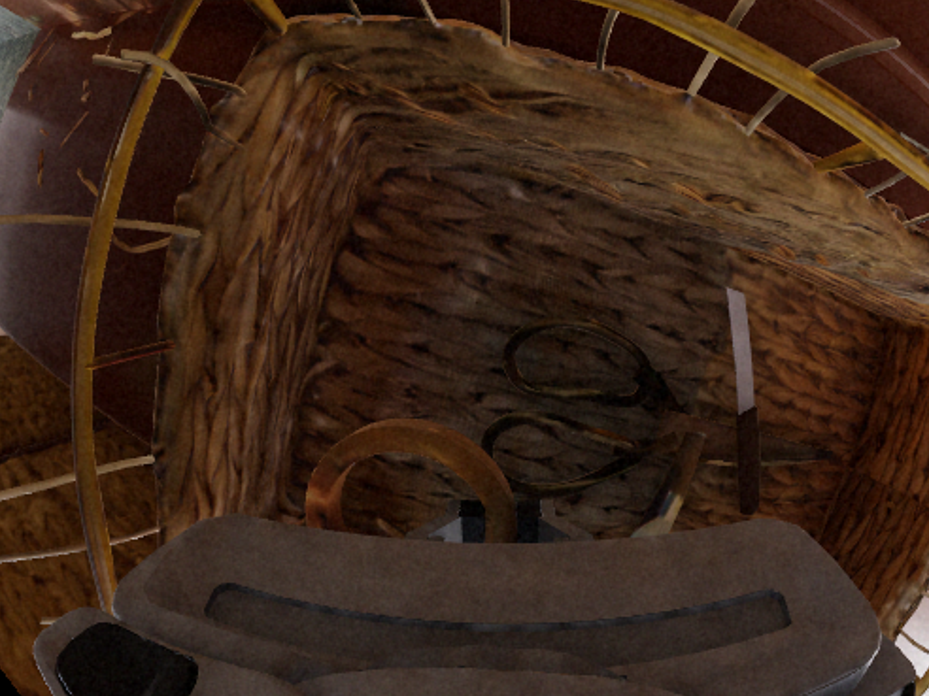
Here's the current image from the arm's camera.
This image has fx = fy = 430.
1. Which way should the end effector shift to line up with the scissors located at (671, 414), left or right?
right
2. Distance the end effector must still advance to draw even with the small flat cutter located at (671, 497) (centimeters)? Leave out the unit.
5.8
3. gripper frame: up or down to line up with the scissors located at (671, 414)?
up
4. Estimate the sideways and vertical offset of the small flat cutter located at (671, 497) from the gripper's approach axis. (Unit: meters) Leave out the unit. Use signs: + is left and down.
(-0.100, 0.028)
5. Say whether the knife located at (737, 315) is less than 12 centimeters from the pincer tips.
Nope.
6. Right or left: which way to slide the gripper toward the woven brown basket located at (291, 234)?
left
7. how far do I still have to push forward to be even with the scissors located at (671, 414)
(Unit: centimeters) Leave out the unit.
5.5
